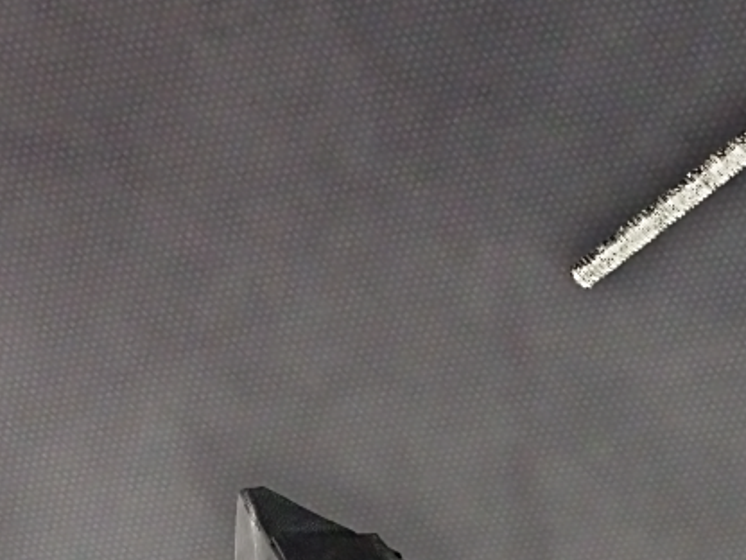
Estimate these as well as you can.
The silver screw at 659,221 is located 8 cm from the end effector's fingertips.
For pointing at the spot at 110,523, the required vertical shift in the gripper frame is down.
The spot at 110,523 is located 4 cm from the end effector's fingertips.
